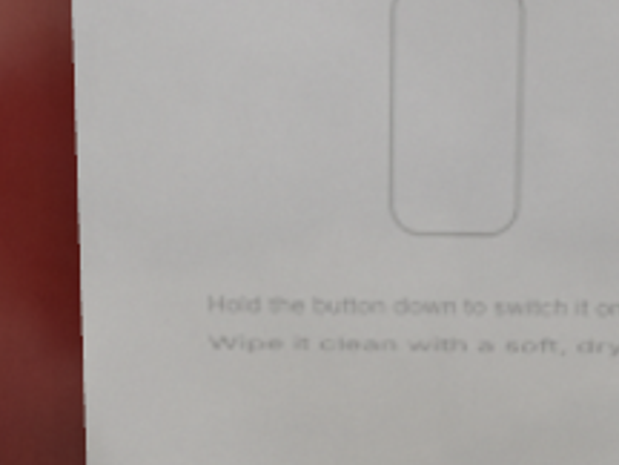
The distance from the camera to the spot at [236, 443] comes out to 0.18 m.
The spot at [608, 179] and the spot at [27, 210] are 0.05 m apart.
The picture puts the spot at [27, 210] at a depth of 0.18 m.
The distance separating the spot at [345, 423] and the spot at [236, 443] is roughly 0.01 m.
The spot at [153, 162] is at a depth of 0.18 m.
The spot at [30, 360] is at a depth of 0.18 m.
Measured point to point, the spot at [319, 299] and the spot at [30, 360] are 0.03 m apart.
